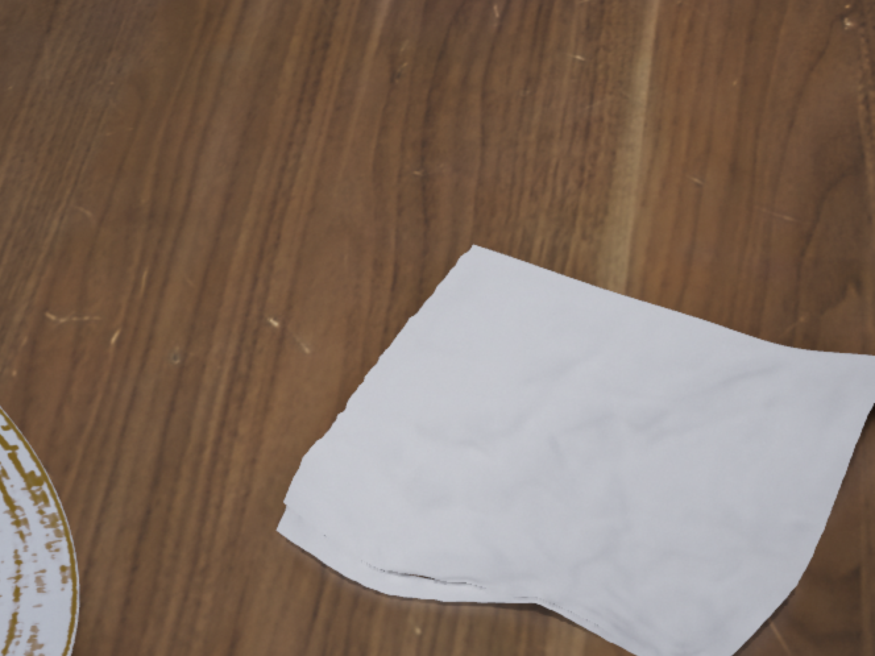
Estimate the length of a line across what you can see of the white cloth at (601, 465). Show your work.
True size ~ 15.0 cm
Edges: (358, 387), (820, 536)
Size in the image = sqrt((820 - 358)**2 + (536 - 387)**2) = 485 px
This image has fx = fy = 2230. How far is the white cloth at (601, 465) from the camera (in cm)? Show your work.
Depth = focal length * true size / size in the image = 2230 * 15.0 / 485 = 69.0 cm
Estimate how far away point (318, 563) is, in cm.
66.6
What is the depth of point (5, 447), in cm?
60.9
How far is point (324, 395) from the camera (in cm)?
72.1
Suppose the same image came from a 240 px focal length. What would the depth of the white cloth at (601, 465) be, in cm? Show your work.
Depth = focal length * true size / size in the image = 240 * 15.0 / 485 = 7.4 cm
